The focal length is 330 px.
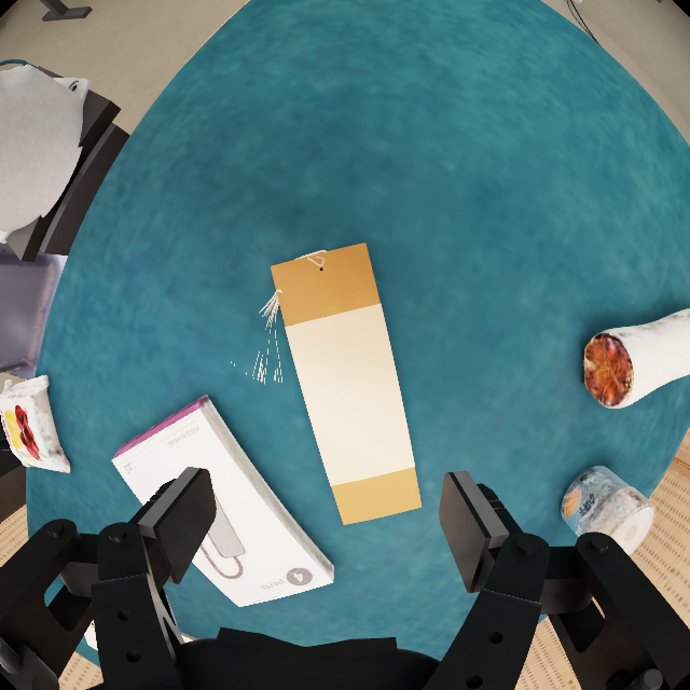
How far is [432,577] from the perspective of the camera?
0.263 m

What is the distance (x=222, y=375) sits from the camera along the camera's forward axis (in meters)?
0.230

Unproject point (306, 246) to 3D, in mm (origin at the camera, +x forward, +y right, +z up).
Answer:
(218, -26, 68)

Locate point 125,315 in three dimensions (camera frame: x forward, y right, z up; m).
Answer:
(0.222, -0.176, 0.024)

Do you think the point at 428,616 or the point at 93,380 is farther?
the point at 428,616

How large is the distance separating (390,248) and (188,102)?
0.693 feet

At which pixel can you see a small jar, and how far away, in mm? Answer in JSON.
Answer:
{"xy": [591, 482], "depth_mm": 228}

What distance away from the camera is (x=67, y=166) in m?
0.182

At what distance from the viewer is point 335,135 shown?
20.7 cm

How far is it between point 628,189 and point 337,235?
0.970 ft

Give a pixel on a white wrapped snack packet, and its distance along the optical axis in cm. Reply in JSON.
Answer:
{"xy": [33, 422], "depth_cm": 20.6}

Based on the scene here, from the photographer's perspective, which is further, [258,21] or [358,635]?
[358,635]

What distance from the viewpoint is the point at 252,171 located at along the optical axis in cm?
20.9

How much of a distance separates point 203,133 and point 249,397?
21.1cm

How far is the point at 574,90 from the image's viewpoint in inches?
7.75

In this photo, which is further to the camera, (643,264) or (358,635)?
(358,635)

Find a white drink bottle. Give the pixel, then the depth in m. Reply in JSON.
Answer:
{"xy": [647, 349], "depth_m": 0.173}

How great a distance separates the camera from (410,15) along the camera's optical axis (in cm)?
18.7

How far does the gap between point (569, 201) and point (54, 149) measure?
1.443 ft

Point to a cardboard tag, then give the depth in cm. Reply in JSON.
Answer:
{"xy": [360, 482], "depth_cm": 24.2}

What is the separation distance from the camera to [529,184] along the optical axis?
213 millimetres
